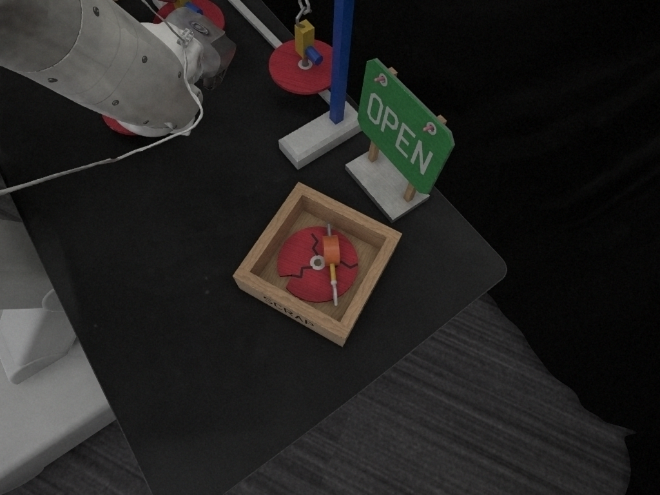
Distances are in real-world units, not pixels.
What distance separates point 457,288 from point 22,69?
567mm

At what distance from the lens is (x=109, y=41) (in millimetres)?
293

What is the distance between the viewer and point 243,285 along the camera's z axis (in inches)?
22.62

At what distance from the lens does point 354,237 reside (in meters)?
0.643

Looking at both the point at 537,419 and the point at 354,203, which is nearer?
the point at 354,203

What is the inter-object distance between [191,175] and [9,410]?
83.7cm

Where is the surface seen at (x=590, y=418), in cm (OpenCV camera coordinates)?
(81.0, 53.3, 125.4)

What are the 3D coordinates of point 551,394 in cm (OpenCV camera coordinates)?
(70.4, 46.6, 127.9)

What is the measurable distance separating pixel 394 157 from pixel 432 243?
154 millimetres

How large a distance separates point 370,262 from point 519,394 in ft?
3.118

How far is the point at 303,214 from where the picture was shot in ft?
2.156

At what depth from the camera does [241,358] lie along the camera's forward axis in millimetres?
572

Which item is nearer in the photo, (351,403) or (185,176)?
(185,176)

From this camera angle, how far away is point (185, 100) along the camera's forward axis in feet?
1.397

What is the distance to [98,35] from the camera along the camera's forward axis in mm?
283

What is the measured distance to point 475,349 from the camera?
1.328m

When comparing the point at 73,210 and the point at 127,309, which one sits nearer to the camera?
the point at 127,309
